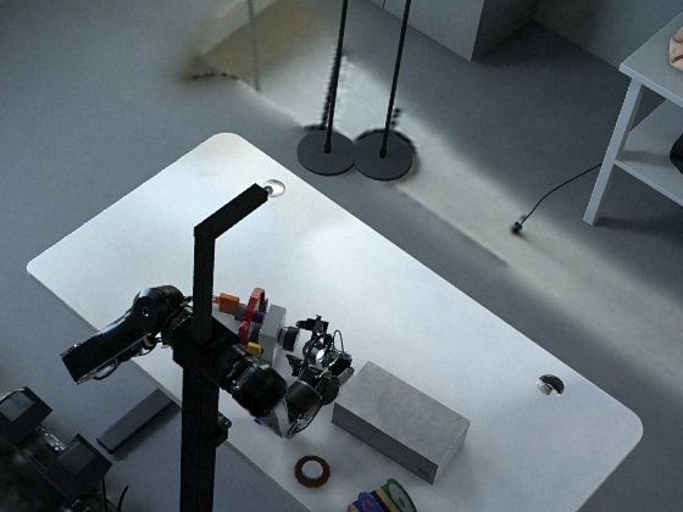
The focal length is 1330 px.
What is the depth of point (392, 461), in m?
3.182
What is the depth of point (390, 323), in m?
3.457
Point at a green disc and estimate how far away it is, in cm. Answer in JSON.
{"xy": [407, 507], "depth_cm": 301.0}
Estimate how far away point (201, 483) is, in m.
3.141
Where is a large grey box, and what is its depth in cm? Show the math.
Position in the image: (394, 417)
Endpoints: (346, 387), (454, 455)
Size in the image = sqrt((454 - 346)^2 + (455 - 387)^2) = 128 px
Actual size ≈ 30.2 cm
Depth = focal length * actual size / size in the image = 1330 * 30.2 / 128 = 313.8 cm
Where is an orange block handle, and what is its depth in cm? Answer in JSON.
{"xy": [225, 306], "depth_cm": 327.6}
